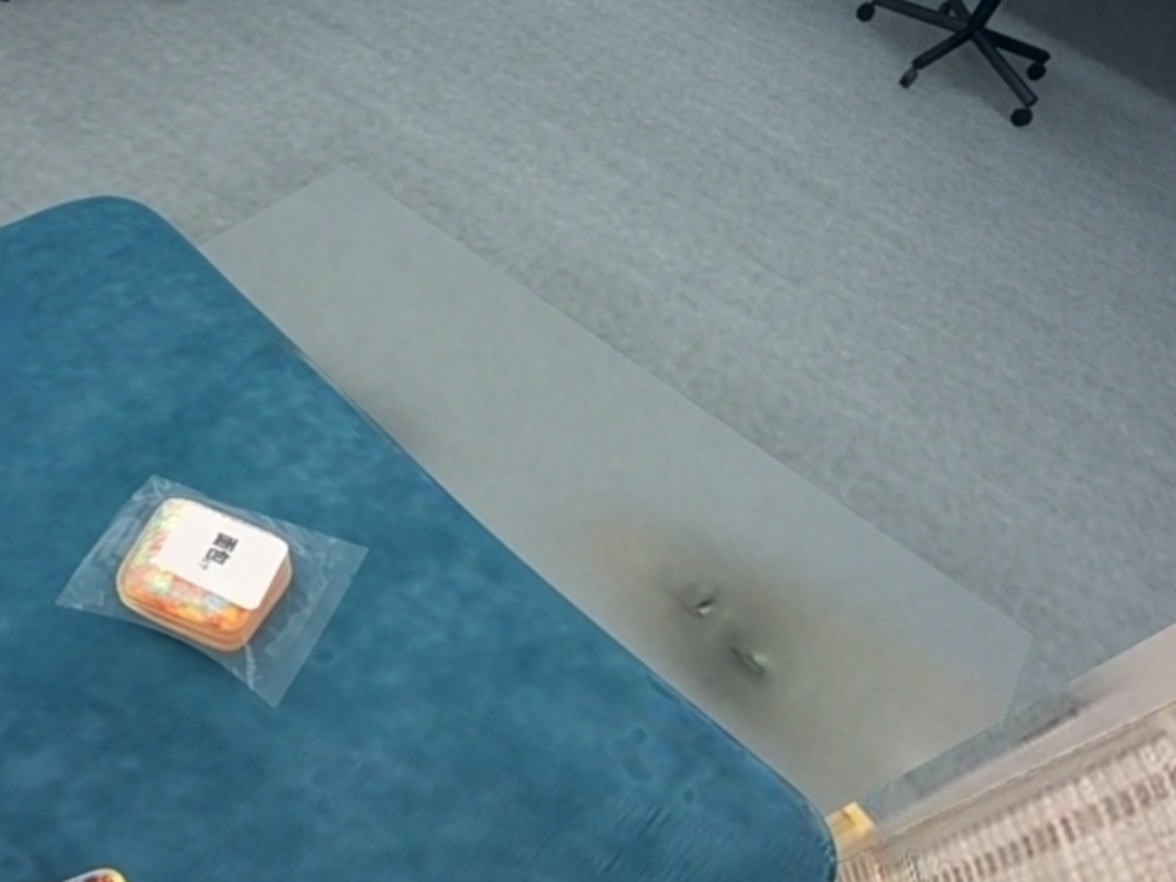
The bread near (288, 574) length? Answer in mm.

about 135 mm

